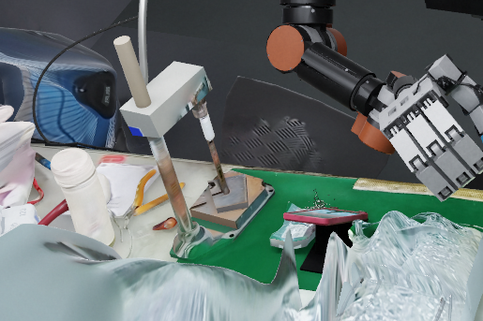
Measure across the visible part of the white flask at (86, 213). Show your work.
Actual size ~ 6.3 cm
Endpoints: (72, 219), (106, 207)
Size in pixels = sqrt((106 - 72)**2 + (219 - 207)**2) = 36 px
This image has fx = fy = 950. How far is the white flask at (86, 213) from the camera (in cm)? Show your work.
Distance from the camera = focal length * actual size / size in pixels = 950 * 6.3 / 36 = 166.2 cm
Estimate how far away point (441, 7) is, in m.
1.597
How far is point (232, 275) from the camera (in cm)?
139.9
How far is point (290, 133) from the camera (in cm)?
248.2
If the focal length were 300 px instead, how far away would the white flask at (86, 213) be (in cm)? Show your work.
Distance from the camera = focal length * actual size / size in pixels = 300 * 6.3 / 36 = 52.5 cm
